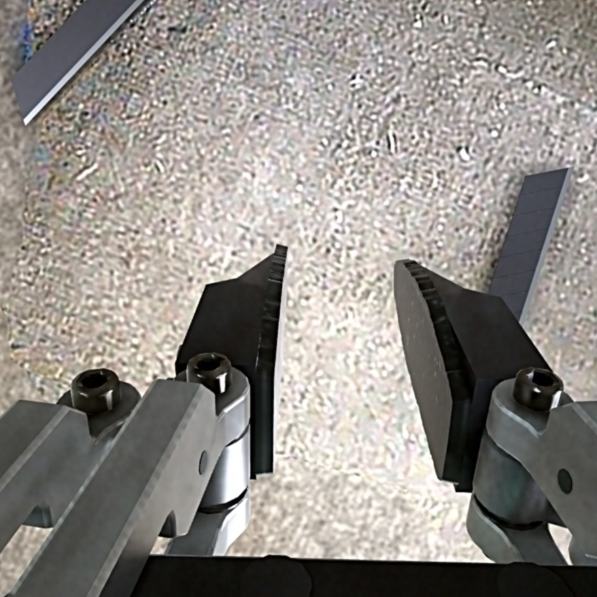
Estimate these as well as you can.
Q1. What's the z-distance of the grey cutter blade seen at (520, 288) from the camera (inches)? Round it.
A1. 10 inches

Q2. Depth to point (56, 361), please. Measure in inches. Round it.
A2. 10 inches

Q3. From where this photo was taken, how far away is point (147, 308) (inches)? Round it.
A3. 10 inches

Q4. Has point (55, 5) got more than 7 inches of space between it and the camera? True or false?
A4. True

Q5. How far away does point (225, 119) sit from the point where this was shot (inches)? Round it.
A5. 10 inches

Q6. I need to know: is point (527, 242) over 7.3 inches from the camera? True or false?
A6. True

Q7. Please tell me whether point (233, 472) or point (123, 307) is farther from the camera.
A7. Point (123, 307)

